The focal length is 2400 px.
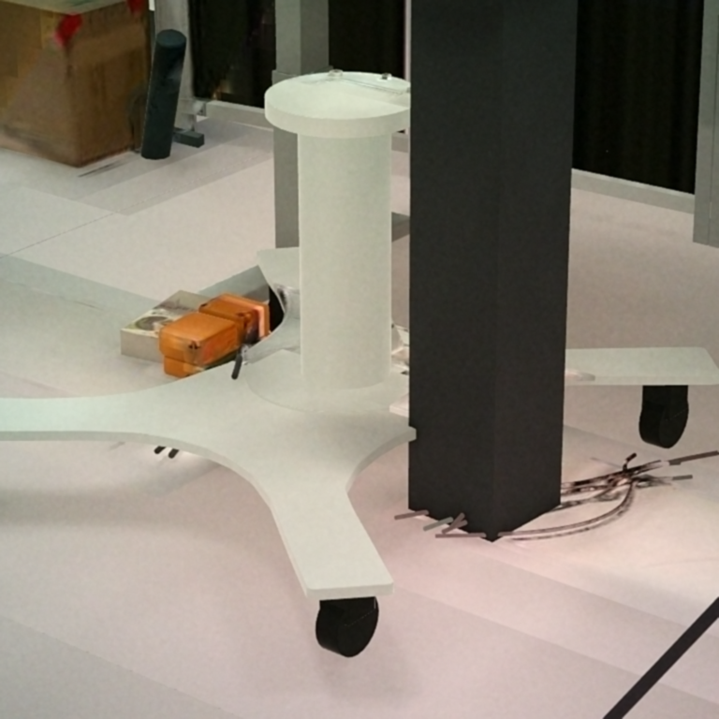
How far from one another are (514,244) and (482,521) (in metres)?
0.369

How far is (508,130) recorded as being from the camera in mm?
2812

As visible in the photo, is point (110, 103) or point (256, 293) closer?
point (256, 293)

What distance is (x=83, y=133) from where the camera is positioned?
170.86 inches

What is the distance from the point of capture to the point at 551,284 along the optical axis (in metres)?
2.963

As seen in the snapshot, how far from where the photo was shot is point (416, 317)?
2.988 meters

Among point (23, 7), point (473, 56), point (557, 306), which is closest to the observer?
point (473, 56)

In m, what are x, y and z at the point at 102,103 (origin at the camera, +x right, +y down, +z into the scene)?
(-0.466, -0.464, 4.357)

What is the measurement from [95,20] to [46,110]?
0.641ft

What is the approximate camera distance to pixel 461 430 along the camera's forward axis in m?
2.993

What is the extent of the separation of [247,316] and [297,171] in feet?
1.162

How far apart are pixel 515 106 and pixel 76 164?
1703 mm

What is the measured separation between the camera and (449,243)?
291.1 centimetres

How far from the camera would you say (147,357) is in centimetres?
354.9

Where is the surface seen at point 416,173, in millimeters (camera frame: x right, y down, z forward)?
(69, -225, 2914)

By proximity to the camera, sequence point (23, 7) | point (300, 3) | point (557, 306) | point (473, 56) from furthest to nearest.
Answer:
1. point (23, 7)
2. point (300, 3)
3. point (557, 306)
4. point (473, 56)

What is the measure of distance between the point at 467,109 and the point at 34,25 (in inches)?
65.96

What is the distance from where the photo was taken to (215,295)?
3.709m

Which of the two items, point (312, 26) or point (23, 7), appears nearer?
point (312, 26)

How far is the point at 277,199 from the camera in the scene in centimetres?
381.6

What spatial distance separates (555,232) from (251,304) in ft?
2.407

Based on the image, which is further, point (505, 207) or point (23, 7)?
point (23, 7)

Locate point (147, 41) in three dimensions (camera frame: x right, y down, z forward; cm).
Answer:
(-38.9, -58.3, 440.5)
